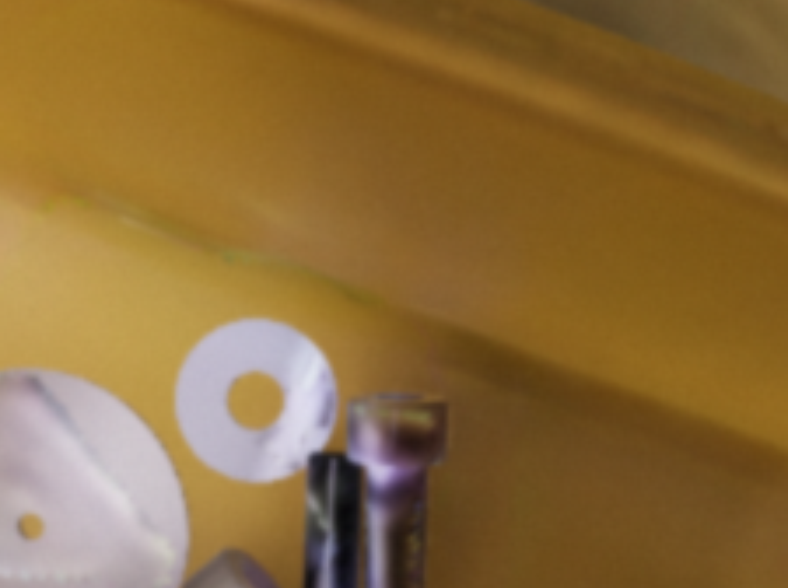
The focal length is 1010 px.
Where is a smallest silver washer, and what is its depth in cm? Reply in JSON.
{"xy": [271, 341], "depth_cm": 10.1}
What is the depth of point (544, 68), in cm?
4.6
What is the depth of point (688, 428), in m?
0.100
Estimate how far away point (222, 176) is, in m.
0.079
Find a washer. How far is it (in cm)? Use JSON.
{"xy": [15, 579], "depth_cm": 9.7}
